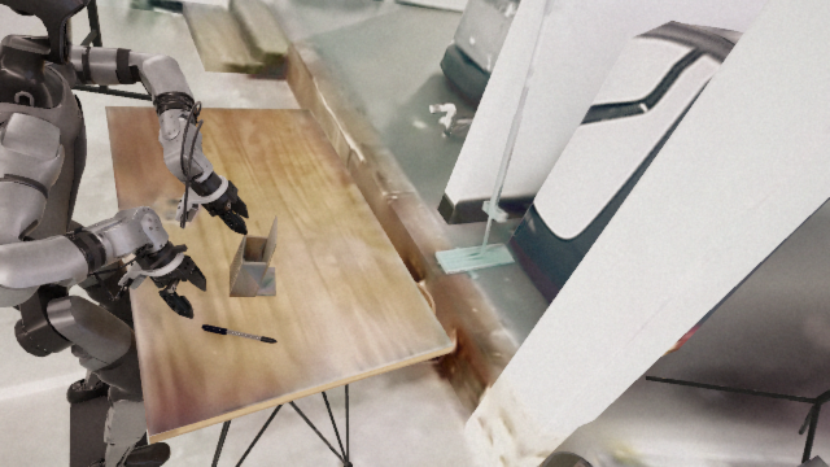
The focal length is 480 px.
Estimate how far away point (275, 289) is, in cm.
102.3
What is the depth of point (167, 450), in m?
1.38
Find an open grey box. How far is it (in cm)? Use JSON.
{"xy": [248, 283], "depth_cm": 97.3}
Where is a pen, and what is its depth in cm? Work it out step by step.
Location: (253, 336)
Edge pixels: (201, 326), (277, 342)
Apparent span = √((277 - 201)² + (342 - 326)²) = 78 px
True span ≈ 14.5 cm
Distance = focal length × true span / apparent span = 480 × 14.5 / 78 = 89.2 cm
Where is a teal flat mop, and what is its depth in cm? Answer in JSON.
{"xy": [502, 253], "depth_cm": 206.0}
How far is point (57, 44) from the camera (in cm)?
68.7
